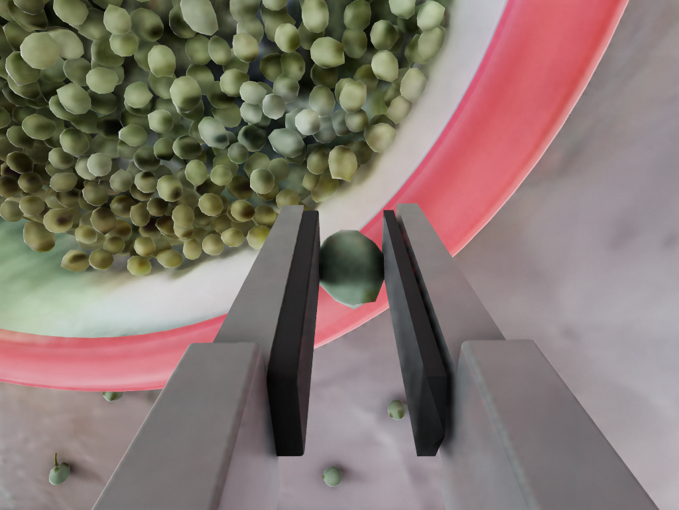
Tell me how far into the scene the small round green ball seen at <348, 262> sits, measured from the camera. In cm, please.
Approx. 7.2 cm
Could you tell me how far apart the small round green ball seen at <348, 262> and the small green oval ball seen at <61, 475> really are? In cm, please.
Approx. 36.3 cm
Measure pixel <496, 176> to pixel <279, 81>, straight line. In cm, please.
Approx. 9.6 cm
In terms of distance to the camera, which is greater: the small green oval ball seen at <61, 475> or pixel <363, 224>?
The small green oval ball seen at <61, 475>
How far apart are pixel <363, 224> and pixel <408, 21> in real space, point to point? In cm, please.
Approx. 9.2 cm
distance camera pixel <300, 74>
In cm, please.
Approx. 16.5 cm
